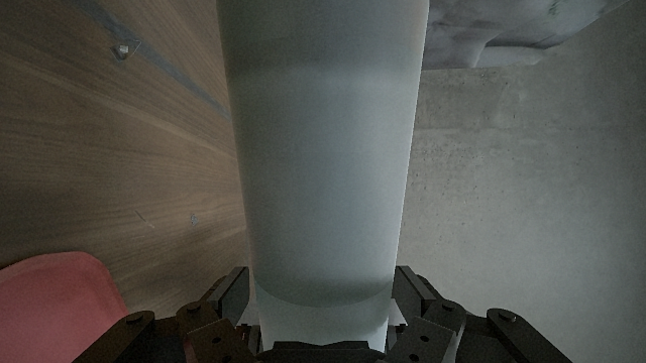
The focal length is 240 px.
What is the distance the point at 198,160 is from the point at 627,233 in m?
1.45

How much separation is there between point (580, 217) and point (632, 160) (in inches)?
11.94

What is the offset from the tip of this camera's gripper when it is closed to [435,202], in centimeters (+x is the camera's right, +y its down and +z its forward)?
(42.3, 1.9, 74.0)

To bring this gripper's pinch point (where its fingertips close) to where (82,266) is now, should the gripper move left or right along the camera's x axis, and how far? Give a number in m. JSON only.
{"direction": "left", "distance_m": 0.204}

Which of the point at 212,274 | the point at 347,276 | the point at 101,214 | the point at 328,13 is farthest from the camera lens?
the point at 212,274

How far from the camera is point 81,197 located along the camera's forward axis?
0.671 ft

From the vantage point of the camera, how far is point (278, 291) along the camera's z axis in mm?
100

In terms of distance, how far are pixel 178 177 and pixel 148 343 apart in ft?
0.99

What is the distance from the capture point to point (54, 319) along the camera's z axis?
0.596 feet

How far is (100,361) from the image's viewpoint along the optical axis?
0.224ft

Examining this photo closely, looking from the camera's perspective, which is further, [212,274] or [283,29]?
[212,274]

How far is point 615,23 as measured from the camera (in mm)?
944

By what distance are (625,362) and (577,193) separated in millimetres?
617

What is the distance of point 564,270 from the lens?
868 mm

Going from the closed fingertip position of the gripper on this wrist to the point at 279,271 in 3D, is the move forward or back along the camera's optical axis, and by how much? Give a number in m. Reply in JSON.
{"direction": "back", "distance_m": 0.048}

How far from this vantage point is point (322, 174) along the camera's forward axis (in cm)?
8.1

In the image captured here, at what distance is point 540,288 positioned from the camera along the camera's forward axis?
33.96 inches

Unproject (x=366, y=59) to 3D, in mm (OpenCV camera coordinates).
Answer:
(14, -38, 74)

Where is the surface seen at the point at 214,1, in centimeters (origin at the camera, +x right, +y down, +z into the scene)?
(-21.0, -34.8, 45.6)

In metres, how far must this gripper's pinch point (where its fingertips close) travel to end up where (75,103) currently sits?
0.25

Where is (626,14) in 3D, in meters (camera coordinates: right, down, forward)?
(1.217, -0.671, 0.947)

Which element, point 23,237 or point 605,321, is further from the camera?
point 605,321

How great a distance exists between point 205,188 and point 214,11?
1.123 ft

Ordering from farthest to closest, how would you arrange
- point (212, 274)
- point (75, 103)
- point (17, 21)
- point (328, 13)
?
point (212, 274)
point (75, 103)
point (17, 21)
point (328, 13)

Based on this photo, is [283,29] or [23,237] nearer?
[283,29]

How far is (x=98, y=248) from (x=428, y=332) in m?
0.28

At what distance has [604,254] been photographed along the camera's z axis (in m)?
0.87
